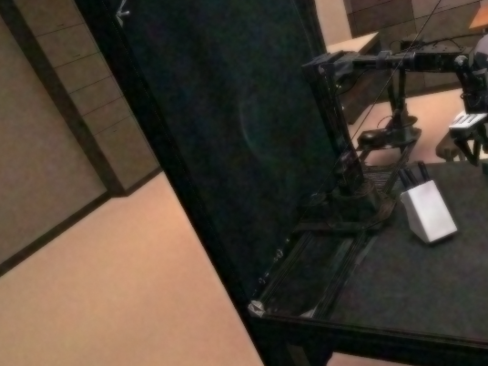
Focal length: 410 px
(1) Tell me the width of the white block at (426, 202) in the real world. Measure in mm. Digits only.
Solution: 105
